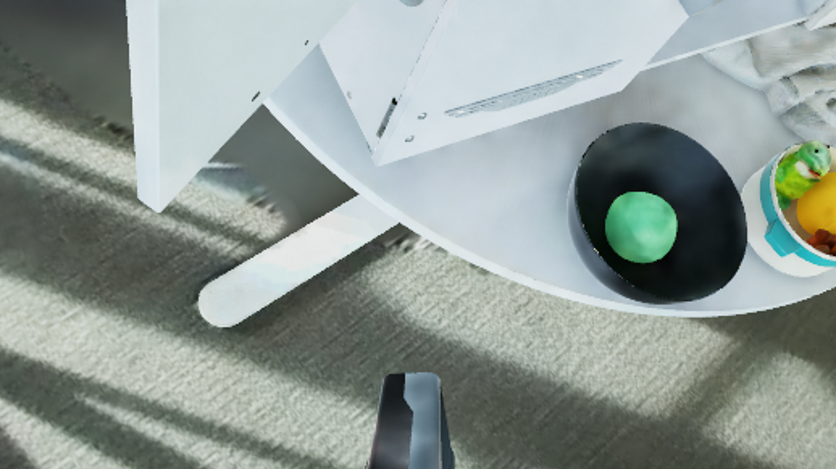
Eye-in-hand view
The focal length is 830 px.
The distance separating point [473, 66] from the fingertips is 0.442 meters.
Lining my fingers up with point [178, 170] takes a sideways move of 0.076 meters to the left.
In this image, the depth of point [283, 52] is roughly 0.284 meters.
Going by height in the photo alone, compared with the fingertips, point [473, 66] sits higher.
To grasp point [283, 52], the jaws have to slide left.
